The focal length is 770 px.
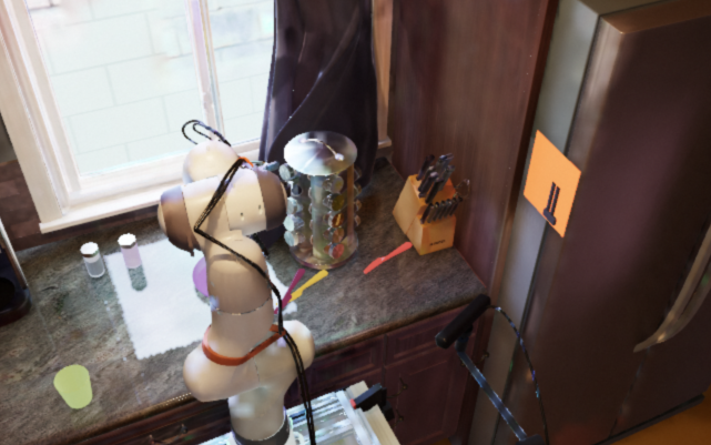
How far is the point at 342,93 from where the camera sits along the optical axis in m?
2.145

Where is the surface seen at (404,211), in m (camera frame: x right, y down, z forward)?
(0.136, -0.031, 2.167)

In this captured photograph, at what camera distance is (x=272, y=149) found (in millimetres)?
2064

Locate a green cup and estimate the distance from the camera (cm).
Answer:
[79, 382], 180.7 cm

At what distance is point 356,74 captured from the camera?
83.66 inches

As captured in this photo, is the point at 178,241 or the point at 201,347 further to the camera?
the point at 201,347

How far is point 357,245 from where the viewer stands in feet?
7.109

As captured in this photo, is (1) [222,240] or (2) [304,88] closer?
(1) [222,240]

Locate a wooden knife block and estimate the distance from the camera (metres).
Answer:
[420, 215], 2.094 metres

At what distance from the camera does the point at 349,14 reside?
199.8cm

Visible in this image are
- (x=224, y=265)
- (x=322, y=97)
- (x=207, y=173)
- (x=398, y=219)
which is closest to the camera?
(x=224, y=265)

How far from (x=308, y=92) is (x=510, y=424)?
1063 mm

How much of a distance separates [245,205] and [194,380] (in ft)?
1.166

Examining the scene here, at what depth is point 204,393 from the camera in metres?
1.417

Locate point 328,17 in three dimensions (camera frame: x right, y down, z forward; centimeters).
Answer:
(-6.9, -53.0, 201.8)

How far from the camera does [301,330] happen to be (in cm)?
148.3

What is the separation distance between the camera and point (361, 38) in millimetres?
2076

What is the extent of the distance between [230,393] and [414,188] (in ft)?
2.747

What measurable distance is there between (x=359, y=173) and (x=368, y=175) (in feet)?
1.022
